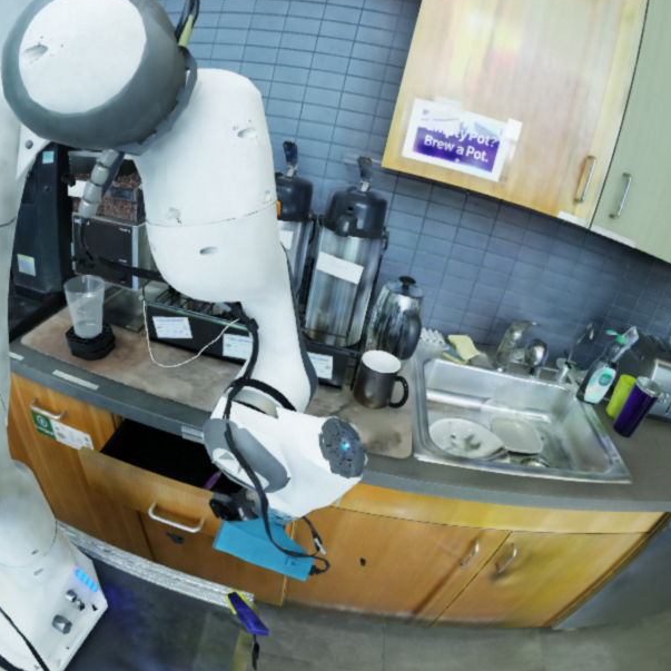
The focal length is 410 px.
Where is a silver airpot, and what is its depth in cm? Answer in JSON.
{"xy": [346, 213], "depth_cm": 85.0}
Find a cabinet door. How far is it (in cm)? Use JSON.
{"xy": [512, 592], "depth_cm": 93.9}
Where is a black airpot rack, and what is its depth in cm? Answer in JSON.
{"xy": [178, 328], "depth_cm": 83.5}
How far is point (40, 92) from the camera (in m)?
0.127
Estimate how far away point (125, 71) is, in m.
0.148
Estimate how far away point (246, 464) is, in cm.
36.6
